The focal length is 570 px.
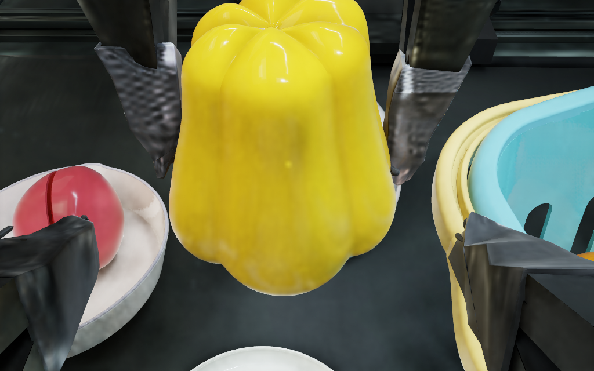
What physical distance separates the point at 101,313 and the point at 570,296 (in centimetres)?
20.7

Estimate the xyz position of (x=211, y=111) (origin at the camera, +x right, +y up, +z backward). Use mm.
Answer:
(-15, 13, -99)

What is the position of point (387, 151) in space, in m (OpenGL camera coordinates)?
(0.021, 0.008, -0.129)

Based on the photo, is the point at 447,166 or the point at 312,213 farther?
the point at 447,166

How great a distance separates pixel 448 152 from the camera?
0.612 ft

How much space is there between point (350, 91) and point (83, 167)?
0.727 feet

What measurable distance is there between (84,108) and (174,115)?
301 mm

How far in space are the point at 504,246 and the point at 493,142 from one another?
0.103 metres

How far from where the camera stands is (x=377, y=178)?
113 mm

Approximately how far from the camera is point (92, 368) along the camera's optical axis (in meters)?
0.270

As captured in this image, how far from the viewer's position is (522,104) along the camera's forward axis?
0.207 meters

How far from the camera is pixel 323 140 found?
0.099 meters

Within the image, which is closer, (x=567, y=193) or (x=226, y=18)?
(x=226, y=18)

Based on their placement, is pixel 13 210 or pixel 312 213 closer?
pixel 312 213

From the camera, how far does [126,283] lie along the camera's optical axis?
0.956 ft

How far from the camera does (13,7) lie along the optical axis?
494mm

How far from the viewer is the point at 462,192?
0.577ft
